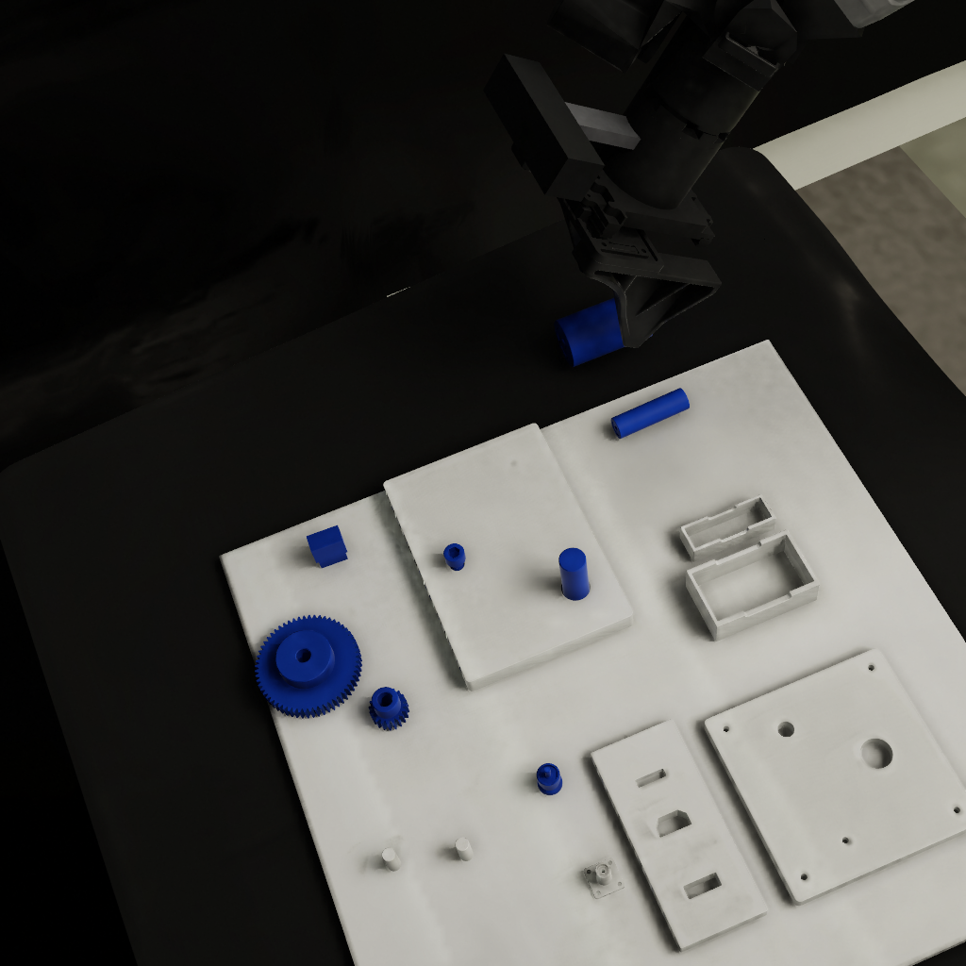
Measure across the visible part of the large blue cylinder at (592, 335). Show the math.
Physical size ≈ 3.3 cm
Endpoints: (582, 310), (600, 356)
Size in pixels = √((600 - 582)² + (356 - 310)²) = 49 px
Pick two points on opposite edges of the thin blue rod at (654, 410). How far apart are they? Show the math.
Physical size ≈ 5.1 cm
Endpoints: (613, 429), (686, 397)
Size in pixels = √((686 - 613)² + (429 - 397)²) = 80 px
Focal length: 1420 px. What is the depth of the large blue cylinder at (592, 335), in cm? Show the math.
Distance = focal length · physical size / size in pixels = 1420 · 3.3 / 49 = 95.6 cm
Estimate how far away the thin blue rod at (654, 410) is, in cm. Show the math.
Distance = focal length · physical size / size in pixels = 1420 · 5.1 / 80 = 90.5 cm
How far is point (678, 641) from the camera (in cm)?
82.9
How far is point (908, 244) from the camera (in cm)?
215.9
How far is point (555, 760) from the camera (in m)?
0.800
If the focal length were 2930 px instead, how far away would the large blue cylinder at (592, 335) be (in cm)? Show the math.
Distance = focal length · physical size / size in pixels = 2930 · 3.3 / 49 = 197.3 cm
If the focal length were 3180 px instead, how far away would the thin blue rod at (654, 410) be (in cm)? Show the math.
Distance = focal length · physical size / size in pixels = 3180 · 5.1 / 80 = 202.7 cm
